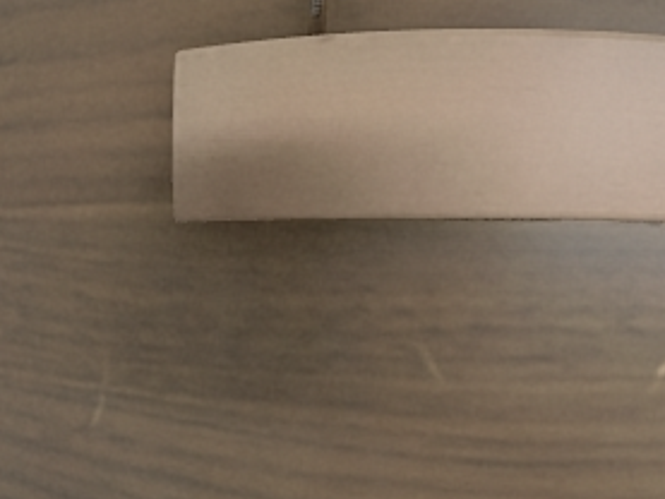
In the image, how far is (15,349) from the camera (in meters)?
0.130

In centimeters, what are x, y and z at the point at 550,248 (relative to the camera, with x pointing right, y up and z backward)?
(3.6, 0.0, -9.6)

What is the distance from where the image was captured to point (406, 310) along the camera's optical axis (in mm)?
104

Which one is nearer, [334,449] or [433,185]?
[433,185]

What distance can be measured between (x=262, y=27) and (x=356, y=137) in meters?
0.034

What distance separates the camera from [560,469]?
9.9cm

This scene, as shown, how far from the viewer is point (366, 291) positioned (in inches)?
4.16

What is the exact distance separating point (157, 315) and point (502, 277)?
0.066m

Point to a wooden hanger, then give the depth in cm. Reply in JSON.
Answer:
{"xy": [546, 118], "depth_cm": 8.1}

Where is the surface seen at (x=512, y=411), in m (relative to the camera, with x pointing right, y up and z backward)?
(0.030, -0.028, -0.101)

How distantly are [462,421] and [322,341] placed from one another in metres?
0.028

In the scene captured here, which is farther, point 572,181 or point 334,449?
point 334,449

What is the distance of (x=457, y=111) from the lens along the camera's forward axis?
8.4 cm

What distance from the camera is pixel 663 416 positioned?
0.093 m

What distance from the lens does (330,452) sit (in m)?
0.111

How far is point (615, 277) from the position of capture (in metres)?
0.094
